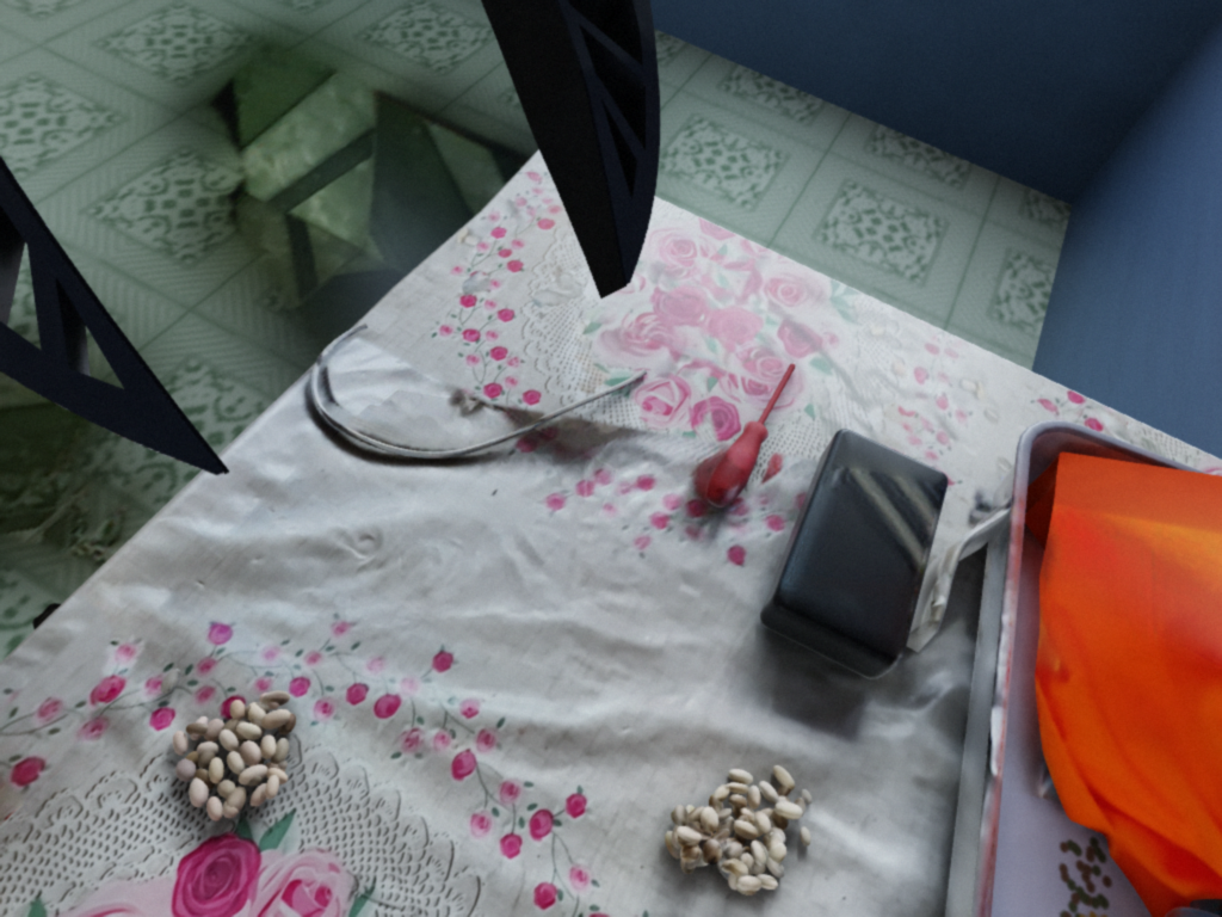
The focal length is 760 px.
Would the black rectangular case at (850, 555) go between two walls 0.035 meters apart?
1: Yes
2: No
2
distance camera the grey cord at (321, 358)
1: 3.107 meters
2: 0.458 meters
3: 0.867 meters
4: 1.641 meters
2
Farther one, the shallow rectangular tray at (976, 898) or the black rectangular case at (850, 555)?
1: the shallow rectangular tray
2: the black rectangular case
2
